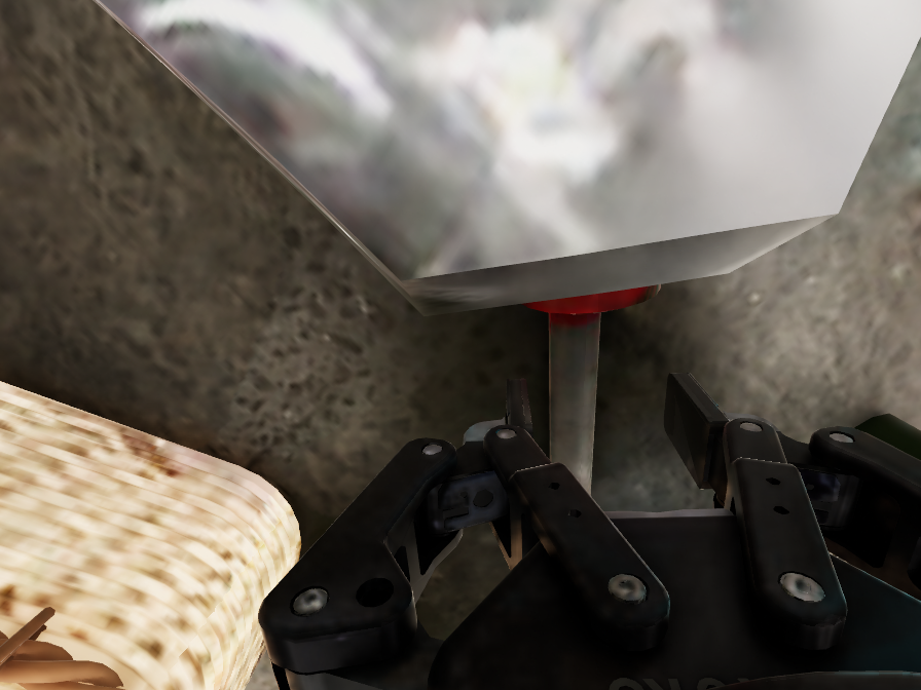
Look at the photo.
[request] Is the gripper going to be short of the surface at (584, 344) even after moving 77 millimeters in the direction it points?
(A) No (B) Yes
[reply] A
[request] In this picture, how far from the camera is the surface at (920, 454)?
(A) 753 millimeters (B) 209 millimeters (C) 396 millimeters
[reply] B
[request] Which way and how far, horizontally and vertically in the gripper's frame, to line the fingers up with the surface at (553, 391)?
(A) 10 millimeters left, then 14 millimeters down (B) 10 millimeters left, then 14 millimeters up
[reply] A
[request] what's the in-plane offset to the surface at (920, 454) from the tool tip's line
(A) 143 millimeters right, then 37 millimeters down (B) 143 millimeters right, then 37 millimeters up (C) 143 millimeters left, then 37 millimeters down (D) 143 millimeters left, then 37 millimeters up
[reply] A
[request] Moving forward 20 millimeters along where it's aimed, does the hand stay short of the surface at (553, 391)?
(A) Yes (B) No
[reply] A
